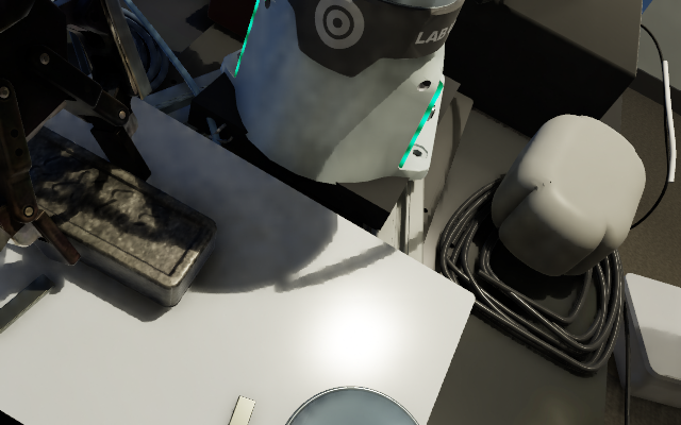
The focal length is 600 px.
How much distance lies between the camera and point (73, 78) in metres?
0.290

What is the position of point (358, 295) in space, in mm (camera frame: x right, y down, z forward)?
(11, 52, 377)

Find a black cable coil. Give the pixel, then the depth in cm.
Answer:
(502, 319), 48.8 cm

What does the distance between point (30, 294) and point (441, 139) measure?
41.4 cm

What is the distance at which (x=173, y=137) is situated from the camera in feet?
1.312

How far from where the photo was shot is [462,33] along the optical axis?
63.8 cm

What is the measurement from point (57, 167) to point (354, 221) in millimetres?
245

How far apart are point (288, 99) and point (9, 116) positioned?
18.6cm

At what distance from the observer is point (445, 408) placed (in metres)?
0.432

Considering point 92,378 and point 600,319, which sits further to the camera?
point 600,319

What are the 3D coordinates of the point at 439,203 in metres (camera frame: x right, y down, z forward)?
(0.094, -0.009, 0.568)

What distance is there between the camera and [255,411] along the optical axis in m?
0.326

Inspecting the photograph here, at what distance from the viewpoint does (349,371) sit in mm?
351

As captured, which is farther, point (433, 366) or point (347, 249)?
point (347, 249)

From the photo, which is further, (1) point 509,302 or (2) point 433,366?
(1) point 509,302

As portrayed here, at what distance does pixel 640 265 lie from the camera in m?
1.876

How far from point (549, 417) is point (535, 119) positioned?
13.35 inches

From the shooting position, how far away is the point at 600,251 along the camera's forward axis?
498mm
